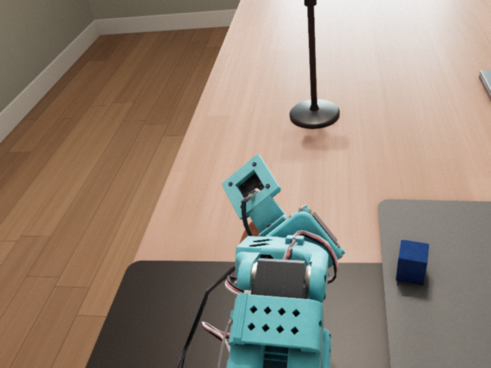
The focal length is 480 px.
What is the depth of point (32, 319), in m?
1.499
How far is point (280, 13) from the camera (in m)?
1.214
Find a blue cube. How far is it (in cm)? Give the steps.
Pixel: (410, 263)
Endpoints: (409, 282), (415, 241)
Span in pixels = √((415 - 409)² + (282 - 241)²) = 41 px
Physical span ≈ 4.5 cm
Depth = focal length × physical span / span in pixels = 480 × 4.5 / 41 = 52.7 cm
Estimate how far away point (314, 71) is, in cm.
76.0
